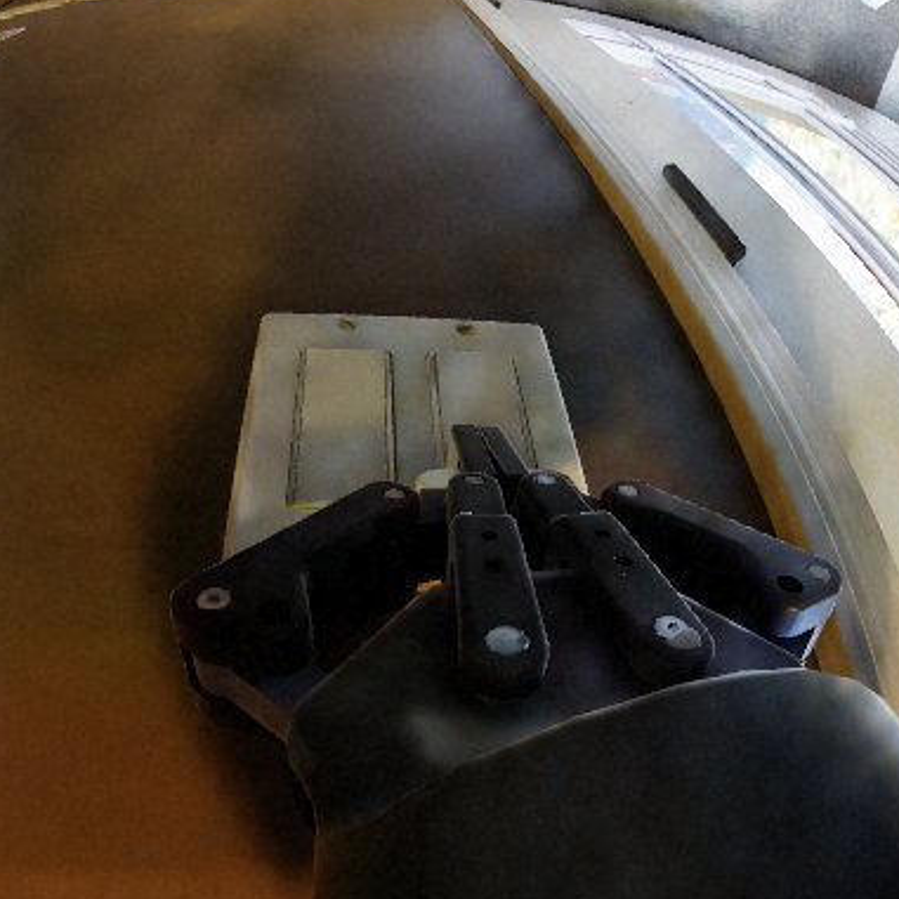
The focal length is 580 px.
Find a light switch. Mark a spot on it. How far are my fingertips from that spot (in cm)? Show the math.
Where the fingertips would meet: at (472, 454), depth ~ 17.2 cm
Light switch: at (345, 440), depth ~ 18.3 cm
Forward = object depth - fingertip depth = 18.3 - 17.2 = 1.1 cm
Right of the fingertips ~ -3.9 cm
Down from the fingertips ~ -0.4 cm
Straight-line distance = sqrt(forward**2 + right**2 + down**2) = sqrt(1.1**2 + (-3.9)**2 + (-0.4)**2) = 4.1 cm
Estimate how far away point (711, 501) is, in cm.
18.5
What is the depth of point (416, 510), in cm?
11.8
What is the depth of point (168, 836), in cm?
10.9
